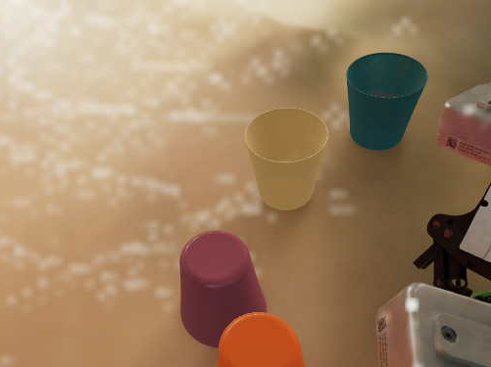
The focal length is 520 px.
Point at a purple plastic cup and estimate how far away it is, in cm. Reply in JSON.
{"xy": [237, 291], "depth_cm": 41.3}
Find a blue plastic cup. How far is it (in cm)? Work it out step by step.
Location: (373, 112)
Endpoints: (357, 143), (396, 53)
Size in pixels = √((396 − 357)² + (143 − 53)²) = 98 px
True size ≈ 10.4 cm
Distance = focal length × true size / size in pixels = 520 × 10.4 / 98 = 55.2 cm
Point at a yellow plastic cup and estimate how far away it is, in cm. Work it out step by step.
Location: (281, 169)
Endpoints: (267, 204), (294, 107)
Size in pixels = √((294 − 267)² + (204 − 107)²) = 101 px
True size ≈ 10.3 cm
Distance = focal length × true size / size in pixels = 520 × 10.3 / 101 = 53.0 cm
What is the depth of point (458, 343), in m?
0.169
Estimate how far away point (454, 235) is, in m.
0.363
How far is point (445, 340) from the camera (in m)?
0.169
